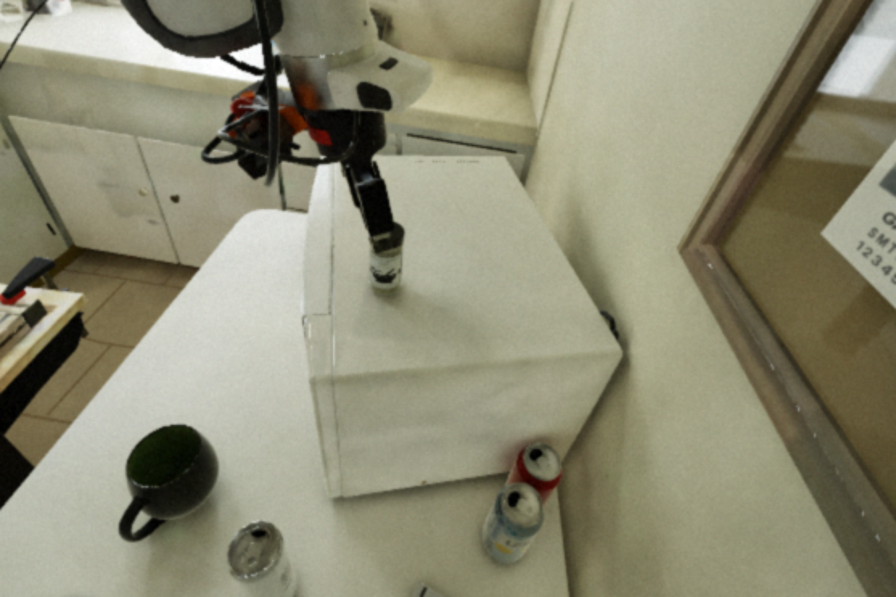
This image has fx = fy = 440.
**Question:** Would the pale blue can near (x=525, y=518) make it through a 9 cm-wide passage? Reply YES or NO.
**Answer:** YES.

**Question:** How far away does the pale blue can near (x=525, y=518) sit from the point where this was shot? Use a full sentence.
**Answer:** The distance from the camera to the pale blue can near (x=525, y=518) comes out to 57.0 cm.

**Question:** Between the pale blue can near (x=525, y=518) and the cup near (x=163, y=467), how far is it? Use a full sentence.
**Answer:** The pale blue can near (x=525, y=518) lies at a distance from the cup near (x=163, y=467) of about 53.2 cm.

